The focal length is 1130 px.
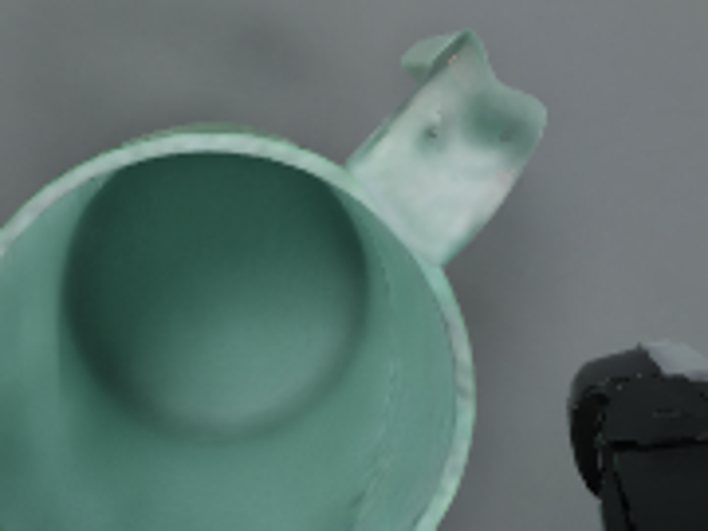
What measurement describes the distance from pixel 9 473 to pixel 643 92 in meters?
0.178

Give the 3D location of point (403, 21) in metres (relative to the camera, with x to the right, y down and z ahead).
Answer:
(0.012, -0.060, 0.276)

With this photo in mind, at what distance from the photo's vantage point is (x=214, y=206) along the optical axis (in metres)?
0.275

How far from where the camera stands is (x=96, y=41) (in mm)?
268

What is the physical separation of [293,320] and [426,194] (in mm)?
109

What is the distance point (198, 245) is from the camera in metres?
0.276

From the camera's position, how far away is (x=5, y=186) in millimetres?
272

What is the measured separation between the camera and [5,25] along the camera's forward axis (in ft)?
0.870

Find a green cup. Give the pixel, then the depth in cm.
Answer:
(237, 462), 26.3 cm

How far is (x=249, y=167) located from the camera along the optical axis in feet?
0.899

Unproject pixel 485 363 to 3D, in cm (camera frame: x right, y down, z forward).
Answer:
(3.2, 2.4, 29.3)

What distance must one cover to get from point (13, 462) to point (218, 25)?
12.2cm

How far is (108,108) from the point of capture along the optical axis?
0.890 ft

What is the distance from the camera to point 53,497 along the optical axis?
20.7 cm
